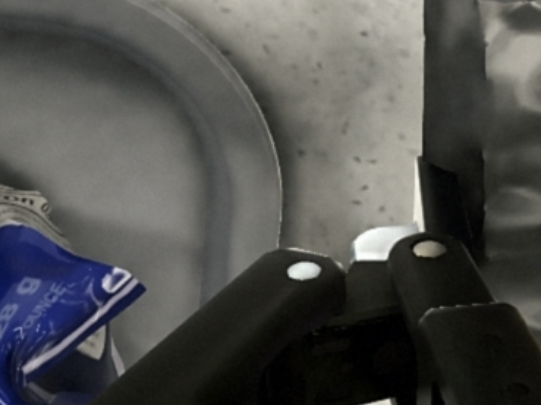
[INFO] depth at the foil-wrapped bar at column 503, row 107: 5.6 inches
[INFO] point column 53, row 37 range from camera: 8.6 inches
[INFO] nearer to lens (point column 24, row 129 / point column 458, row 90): Point column 458, row 90
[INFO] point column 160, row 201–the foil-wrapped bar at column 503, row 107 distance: 4.7 inches
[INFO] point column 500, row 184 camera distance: 5.9 inches
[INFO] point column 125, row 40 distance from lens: 7.9 inches
